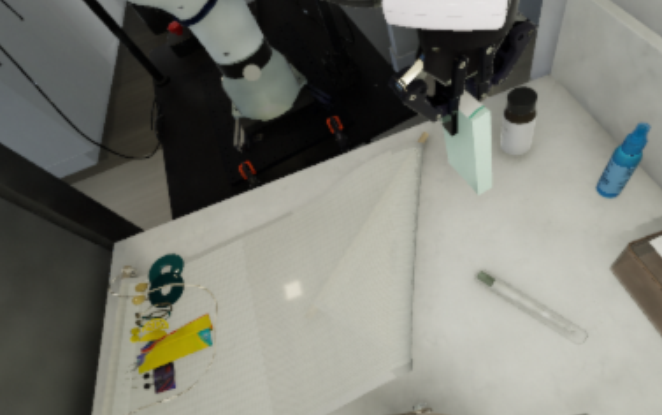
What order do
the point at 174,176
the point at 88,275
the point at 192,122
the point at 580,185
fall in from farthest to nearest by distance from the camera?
1. the point at 192,122
2. the point at 174,176
3. the point at 88,275
4. the point at 580,185

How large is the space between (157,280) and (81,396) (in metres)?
0.176

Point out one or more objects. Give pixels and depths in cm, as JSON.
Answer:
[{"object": "translucent sheet", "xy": [274, 334], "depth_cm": 50.2}]

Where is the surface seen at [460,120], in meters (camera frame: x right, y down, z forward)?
(0.134, -0.086, 0.336)

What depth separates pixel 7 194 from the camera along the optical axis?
605 millimetres

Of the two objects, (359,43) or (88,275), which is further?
(359,43)

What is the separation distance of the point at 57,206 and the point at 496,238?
0.683 m

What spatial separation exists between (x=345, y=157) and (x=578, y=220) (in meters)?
0.378

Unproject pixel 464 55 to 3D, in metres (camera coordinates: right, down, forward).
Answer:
(0.112, -0.123, 0.274)

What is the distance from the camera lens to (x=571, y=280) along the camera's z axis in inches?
15.80

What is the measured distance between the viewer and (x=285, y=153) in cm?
81.4

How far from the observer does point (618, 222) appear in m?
0.413

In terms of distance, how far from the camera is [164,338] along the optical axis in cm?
55.4

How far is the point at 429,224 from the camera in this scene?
510mm

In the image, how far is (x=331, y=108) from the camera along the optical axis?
84.2cm

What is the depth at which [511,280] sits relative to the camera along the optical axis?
42.8 cm

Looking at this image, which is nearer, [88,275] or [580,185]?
[580,185]

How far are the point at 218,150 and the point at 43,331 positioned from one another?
488 mm
